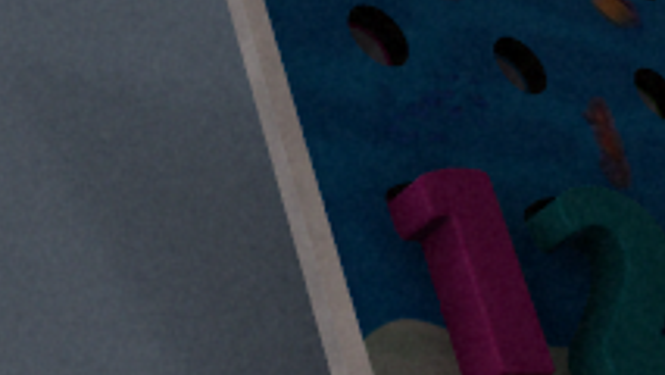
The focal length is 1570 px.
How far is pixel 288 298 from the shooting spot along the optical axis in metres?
0.29

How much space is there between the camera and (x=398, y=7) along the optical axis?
0.872 feet

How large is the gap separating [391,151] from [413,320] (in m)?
0.03

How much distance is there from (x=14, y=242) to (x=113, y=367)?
32 millimetres

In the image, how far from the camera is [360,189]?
9.27 inches

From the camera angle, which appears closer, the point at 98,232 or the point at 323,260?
the point at 323,260

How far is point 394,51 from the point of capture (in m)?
0.27

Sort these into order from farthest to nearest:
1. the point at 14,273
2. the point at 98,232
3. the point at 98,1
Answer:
the point at 98,1, the point at 98,232, the point at 14,273

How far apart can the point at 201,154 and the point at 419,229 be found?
9.8 centimetres

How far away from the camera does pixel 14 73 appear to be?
315 millimetres

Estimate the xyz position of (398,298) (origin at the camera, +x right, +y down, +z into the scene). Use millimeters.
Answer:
(10, 16, 227)

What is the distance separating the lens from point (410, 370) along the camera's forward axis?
0.22 metres

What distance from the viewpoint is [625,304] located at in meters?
0.25

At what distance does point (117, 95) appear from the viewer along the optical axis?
12.88 inches

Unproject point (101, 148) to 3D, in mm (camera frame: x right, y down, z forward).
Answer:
(-44, -7, 306)

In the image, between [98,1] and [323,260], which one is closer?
[323,260]

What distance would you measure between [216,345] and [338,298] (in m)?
0.05

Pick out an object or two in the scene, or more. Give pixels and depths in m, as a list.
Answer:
- magenta number (494, 332): 0.224 m
